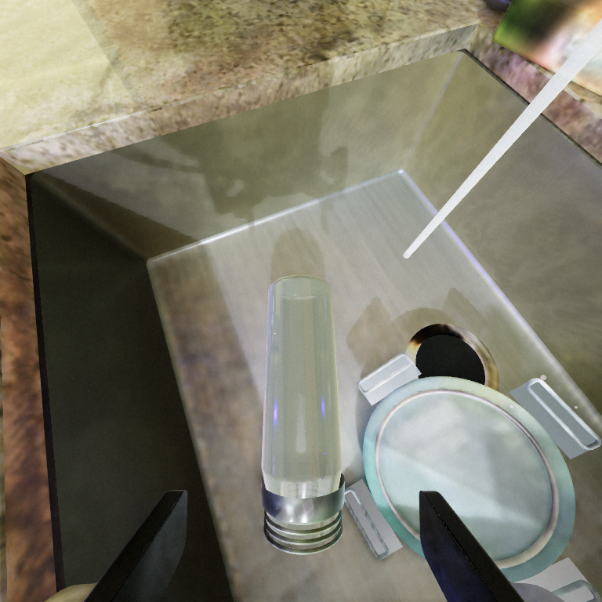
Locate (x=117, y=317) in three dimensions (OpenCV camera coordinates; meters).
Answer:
(-0.156, 0.014, 0.190)

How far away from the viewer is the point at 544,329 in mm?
246

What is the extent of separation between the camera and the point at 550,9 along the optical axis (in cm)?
15.6

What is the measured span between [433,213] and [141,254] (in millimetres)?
389

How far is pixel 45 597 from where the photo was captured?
8.6cm

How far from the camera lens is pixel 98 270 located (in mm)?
190

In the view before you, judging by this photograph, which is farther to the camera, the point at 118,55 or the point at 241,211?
the point at 241,211

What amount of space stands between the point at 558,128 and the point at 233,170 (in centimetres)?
28.0

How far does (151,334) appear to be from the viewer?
0.229 meters

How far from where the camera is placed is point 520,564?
165mm

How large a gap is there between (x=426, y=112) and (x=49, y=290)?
0.393 meters

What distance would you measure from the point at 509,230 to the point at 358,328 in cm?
18.9

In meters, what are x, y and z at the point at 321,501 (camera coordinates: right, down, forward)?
(0.015, 0.141, 0.157)

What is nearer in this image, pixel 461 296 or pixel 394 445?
pixel 394 445

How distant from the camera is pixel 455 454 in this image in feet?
0.622

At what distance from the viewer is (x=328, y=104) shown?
208mm

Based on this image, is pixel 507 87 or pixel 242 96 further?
pixel 507 87

